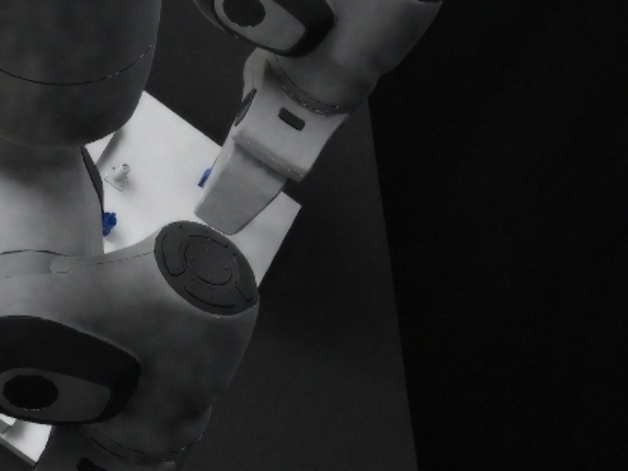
estimated 3D distance, the spot at column 246, row 82 to the spot at column 43, row 197	0.50 metres
estimated 3D distance, the spot at column 240, row 62 to the spot at column 222, row 21	0.33 metres
estimated 3D distance, the spot at column 159, row 107 to the spot at column 112, row 33	0.89 metres
